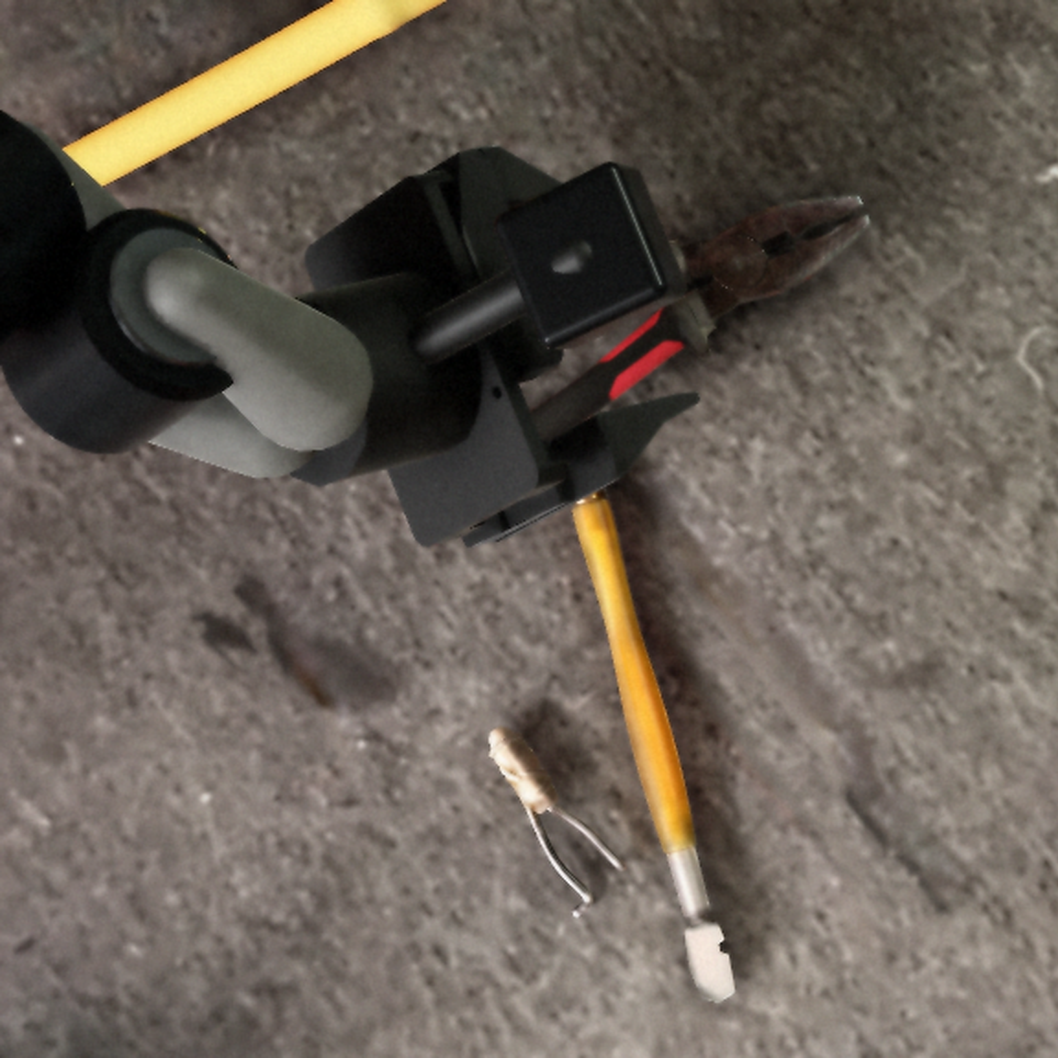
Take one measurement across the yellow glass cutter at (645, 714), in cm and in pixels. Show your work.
Actual size ≈ 16.8 cm
Edge pixels: (591, 502), (718, 1002)
Size in the image = √((718 - 591)² + (1002 - 502)²) = 516 px
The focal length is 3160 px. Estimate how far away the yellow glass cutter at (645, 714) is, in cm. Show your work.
Distance from the camera = focal length × actual size / size in the image = 3160 × 16.8 / 516 = 102.9 cm
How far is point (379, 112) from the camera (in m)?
1.061
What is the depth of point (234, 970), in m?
1.041
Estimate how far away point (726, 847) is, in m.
1.038
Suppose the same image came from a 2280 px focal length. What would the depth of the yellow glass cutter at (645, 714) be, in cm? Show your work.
Distance from the camera = focal length × actual size / size in the image = 2280 × 16.8 / 516 = 74.2 cm
